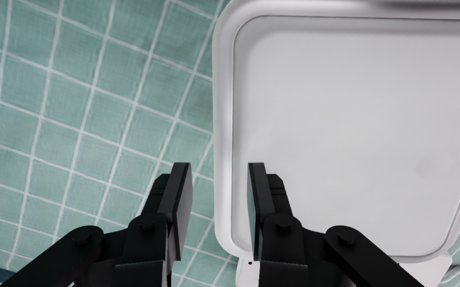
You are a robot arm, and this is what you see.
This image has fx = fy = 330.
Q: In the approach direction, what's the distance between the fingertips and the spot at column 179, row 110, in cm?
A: 16.8 cm
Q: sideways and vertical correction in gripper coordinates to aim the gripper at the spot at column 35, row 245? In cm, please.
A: 21.9 cm left, 19.6 cm down
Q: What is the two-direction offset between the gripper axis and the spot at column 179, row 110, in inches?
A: 1.6 in left, 1.1 in down
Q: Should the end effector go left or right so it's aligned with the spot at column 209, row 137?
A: left
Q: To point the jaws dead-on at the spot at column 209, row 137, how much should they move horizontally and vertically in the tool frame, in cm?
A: 1.5 cm left, 5.7 cm down
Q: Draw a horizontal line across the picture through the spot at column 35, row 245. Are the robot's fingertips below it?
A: no
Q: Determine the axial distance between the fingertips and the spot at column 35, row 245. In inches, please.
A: 6.7 in
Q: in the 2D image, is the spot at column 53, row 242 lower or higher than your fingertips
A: lower
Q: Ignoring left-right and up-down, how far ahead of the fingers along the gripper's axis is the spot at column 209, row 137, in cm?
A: 16.8 cm
